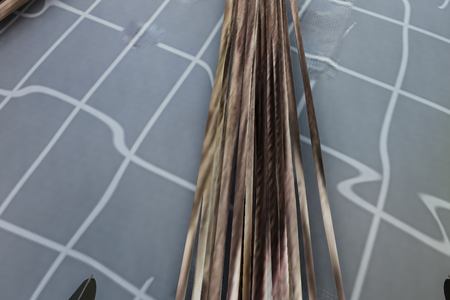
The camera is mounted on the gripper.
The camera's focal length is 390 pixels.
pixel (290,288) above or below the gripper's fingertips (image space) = below
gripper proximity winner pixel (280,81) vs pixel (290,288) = pixel (290,288)
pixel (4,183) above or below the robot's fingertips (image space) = above
